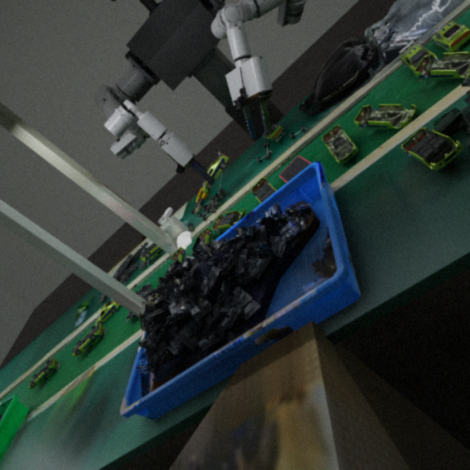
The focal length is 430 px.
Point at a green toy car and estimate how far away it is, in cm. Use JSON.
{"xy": [220, 164], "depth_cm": 136.6}
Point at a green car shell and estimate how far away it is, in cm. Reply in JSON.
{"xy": [467, 64], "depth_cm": 88.4}
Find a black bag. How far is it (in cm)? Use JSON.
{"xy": [332, 75], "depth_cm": 126.9}
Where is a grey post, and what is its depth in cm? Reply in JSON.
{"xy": [18, 125], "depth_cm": 124.0}
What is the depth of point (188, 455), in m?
0.696
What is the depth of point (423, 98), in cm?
94.2
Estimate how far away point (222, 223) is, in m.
1.255
